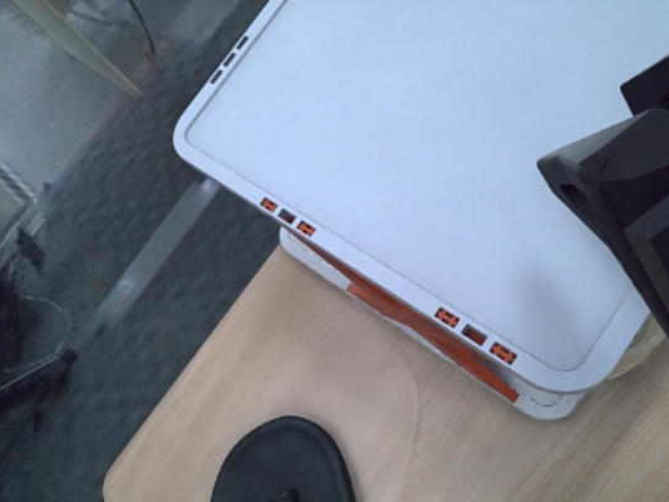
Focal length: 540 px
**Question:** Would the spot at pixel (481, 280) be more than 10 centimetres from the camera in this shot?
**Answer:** Yes

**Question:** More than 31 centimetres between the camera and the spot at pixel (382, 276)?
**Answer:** No

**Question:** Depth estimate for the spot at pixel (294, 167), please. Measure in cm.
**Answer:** 28.1

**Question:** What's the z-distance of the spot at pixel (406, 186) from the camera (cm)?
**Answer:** 25.7

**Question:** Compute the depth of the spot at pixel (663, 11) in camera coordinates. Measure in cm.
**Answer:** 24.8

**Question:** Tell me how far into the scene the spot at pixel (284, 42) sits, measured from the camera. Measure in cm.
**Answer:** 31.3

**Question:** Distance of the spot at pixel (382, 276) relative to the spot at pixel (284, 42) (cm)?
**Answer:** 15.9

